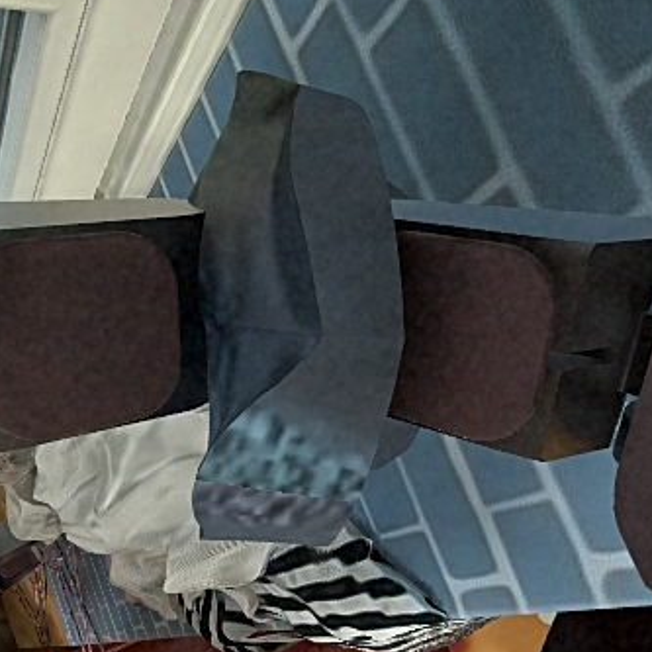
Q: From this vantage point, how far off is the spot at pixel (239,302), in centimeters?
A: Around 9.9 cm.
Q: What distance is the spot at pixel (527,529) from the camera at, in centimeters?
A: Depth: 26.6 cm.
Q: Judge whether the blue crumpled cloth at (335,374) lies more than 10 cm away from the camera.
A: nope
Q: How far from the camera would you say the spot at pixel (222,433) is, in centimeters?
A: It's about 8.2 cm away.
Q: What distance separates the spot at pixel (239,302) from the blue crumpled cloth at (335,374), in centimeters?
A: 2.3 cm or so.
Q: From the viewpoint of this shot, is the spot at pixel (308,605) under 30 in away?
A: yep
